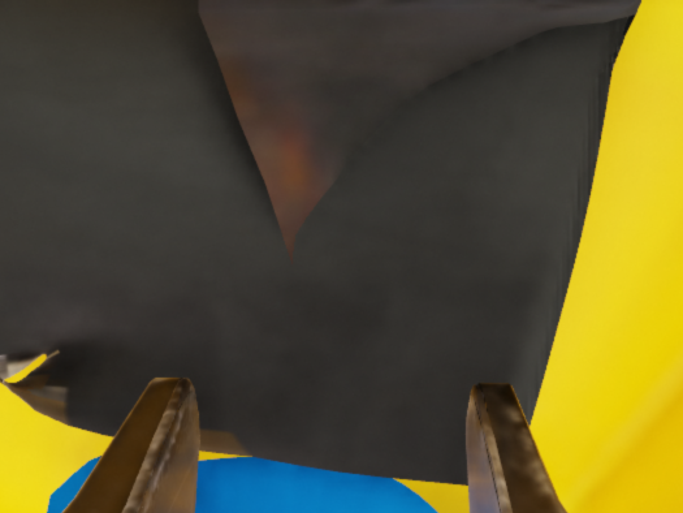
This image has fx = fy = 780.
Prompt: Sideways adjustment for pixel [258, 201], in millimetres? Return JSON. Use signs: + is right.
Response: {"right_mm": -13}

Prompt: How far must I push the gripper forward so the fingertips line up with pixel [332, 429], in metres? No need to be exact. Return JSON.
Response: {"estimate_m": 0.05}

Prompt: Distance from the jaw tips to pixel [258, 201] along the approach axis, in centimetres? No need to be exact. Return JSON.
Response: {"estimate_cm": 3}

